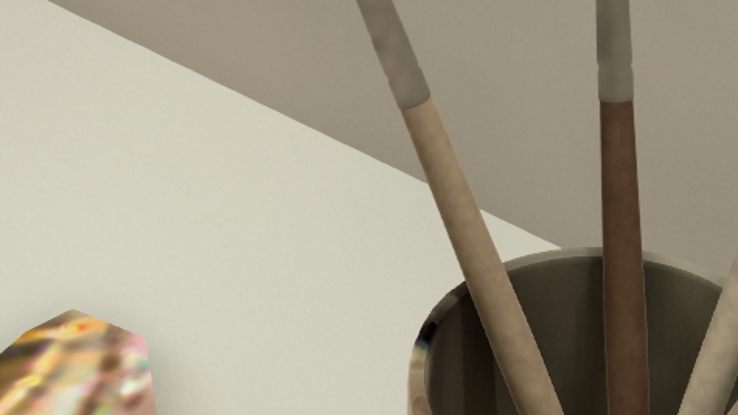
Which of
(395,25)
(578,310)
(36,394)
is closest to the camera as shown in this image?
(395,25)

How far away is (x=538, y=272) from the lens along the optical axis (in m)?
0.535

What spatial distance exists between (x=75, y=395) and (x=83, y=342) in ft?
0.054

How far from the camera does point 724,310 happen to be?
0.519 meters

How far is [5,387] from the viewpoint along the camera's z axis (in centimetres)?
67.0

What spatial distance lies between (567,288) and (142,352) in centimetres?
15.6

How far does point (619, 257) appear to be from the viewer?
1.729 feet

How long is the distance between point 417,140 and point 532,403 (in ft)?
0.159

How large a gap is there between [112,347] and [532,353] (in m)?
0.166

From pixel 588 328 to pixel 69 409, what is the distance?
0.501ft

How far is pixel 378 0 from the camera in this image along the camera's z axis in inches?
19.75

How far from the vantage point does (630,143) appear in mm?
523

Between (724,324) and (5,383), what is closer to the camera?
(724,324)

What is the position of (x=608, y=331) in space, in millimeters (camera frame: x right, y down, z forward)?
(38, 20, 531)

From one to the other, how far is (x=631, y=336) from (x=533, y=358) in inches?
0.63

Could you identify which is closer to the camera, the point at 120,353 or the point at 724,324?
the point at 724,324

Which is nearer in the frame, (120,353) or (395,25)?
(395,25)

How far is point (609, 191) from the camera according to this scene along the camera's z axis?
0.525 meters

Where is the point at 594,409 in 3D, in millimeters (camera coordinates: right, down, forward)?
(37, 33, 554)

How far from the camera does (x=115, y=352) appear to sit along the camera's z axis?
0.674 metres

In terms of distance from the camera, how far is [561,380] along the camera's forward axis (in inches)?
21.65

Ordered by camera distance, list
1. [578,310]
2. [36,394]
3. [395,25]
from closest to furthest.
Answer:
[395,25] → [578,310] → [36,394]

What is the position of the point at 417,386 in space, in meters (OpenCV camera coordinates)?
(0.007, 0.027, 0.511)
